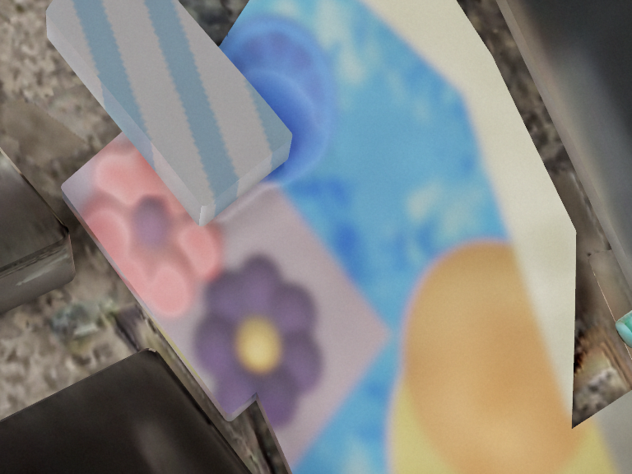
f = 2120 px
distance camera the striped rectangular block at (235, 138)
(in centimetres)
73.7
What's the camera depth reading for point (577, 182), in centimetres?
77.0
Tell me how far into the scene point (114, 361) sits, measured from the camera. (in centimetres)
73.6
